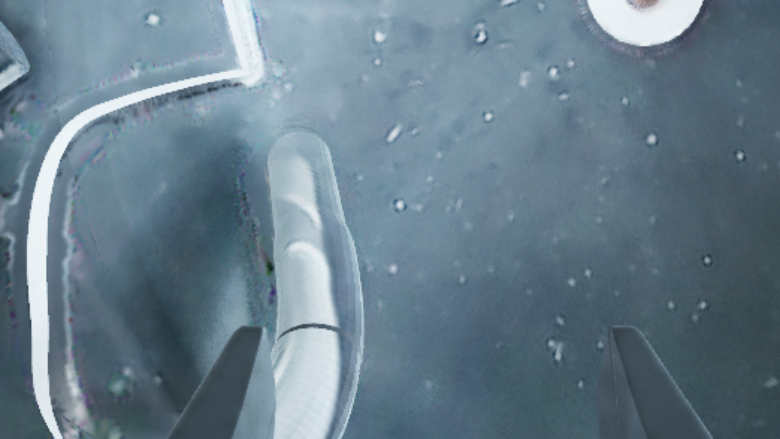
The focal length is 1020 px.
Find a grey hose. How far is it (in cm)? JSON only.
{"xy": [310, 284], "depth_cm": 29.7}
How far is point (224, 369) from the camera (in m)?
0.11
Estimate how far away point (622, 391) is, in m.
0.11
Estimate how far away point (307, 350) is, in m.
0.28
